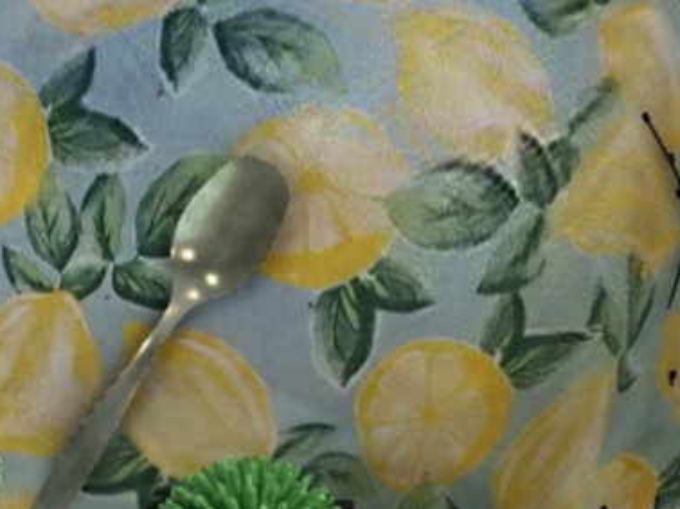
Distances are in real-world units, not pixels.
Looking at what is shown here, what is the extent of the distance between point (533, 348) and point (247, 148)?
15.6cm

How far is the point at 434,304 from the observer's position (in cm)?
22.1

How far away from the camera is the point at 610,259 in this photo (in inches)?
8.96

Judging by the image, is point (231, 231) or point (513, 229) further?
point (513, 229)

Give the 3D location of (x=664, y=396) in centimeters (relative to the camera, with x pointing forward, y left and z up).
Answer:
(24.3, -17.8, -8.3)

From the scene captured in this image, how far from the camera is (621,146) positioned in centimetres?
22.7

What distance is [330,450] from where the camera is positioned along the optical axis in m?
0.220

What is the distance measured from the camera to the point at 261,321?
21.2 cm

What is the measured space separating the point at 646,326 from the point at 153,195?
0.247m

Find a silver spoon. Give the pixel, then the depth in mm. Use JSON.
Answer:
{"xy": [209, 236], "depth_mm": 201}

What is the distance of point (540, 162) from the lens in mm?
223

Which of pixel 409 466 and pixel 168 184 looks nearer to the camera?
pixel 168 184

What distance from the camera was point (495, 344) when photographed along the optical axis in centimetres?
22.7

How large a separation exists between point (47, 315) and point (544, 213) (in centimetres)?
22.4

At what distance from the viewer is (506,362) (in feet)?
0.751

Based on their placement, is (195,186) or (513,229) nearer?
(195,186)

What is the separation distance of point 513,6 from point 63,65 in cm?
20.6

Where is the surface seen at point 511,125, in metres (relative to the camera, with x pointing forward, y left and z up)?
(0.219, -0.078, 0.055)
